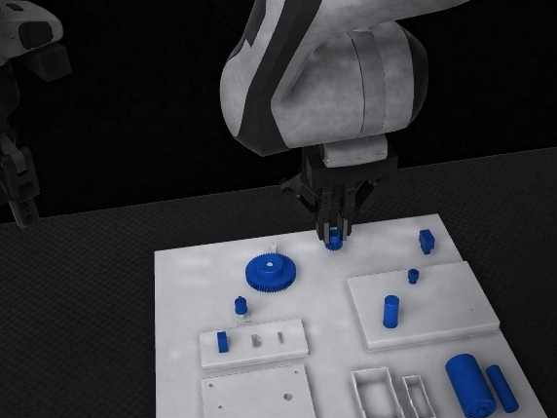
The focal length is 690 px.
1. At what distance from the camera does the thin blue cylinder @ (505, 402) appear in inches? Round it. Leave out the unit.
27
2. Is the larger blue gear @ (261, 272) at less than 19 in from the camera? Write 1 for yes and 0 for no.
0
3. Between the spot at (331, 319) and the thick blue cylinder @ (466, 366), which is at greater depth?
spot at (331, 319)
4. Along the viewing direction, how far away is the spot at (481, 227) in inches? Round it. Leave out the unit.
36
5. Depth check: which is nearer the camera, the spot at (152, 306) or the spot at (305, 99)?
spot at (305, 99)
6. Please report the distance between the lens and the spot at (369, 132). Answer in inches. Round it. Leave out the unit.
24
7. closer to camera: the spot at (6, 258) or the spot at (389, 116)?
spot at (389, 116)
